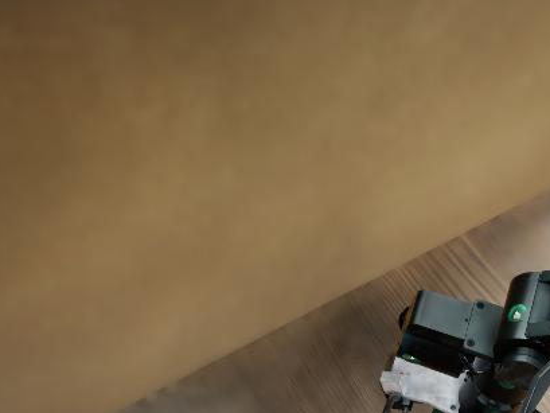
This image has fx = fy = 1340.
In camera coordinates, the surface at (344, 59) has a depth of 117.3 cm.
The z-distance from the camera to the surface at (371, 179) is 134.7 cm.
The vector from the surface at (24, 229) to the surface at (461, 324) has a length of 37.6 cm.
